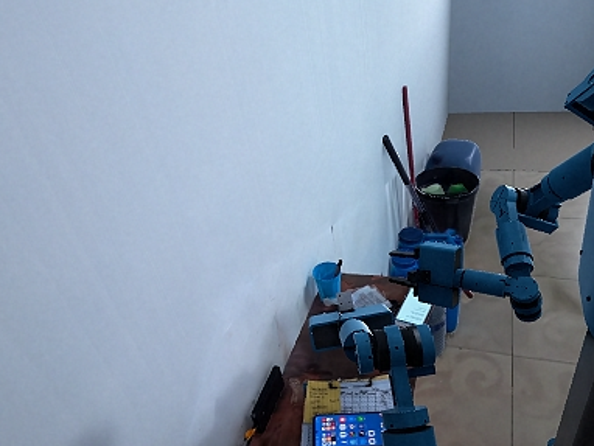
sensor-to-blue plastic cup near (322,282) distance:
119 cm
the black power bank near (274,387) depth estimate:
101 cm
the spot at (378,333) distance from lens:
63 cm
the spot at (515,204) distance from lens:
116 cm
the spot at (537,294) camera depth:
96 cm
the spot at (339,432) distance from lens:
92 cm
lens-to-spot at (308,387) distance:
103 cm
